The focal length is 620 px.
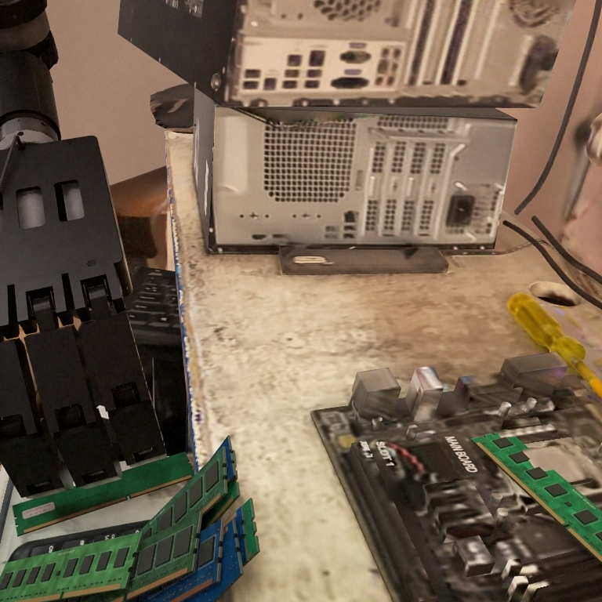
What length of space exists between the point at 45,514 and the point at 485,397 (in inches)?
12.93

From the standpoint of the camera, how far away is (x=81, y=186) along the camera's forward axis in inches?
17.25

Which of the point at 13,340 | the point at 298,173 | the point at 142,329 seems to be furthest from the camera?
the point at 142,329

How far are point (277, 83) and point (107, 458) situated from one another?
31.9 centimetres

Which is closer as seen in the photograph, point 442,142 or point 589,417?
point 589,417

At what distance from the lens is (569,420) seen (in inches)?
17.04

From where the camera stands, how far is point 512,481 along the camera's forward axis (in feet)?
1.201

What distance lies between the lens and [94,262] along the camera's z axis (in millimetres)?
399

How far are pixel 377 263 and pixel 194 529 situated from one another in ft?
1.187

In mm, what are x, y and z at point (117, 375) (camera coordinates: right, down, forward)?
(-115, 47, 388)

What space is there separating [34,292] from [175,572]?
191 mm

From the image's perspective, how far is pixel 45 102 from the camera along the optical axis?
494mm

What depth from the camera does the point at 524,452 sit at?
38.5 cm

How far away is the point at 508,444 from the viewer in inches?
15.43

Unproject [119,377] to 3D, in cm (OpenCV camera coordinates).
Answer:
(-11.4, 4.8, 38.9)

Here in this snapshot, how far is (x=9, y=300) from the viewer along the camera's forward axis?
380mm

